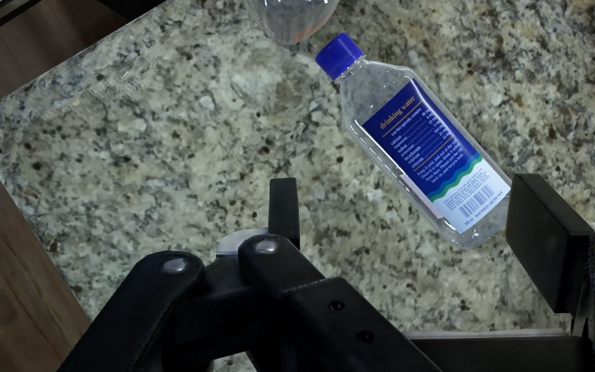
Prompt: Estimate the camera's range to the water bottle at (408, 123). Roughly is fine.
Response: Roughly 40 cm.

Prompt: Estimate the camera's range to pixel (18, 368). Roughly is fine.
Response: Roughly 136 cm.

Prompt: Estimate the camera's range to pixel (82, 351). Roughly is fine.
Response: Roughly 9 cm.

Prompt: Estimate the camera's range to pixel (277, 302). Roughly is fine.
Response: Roughly 10 cm.

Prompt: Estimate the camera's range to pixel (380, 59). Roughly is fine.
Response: Roughly 46 cm.

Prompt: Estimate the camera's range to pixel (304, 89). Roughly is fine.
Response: Roughly 46 cm.

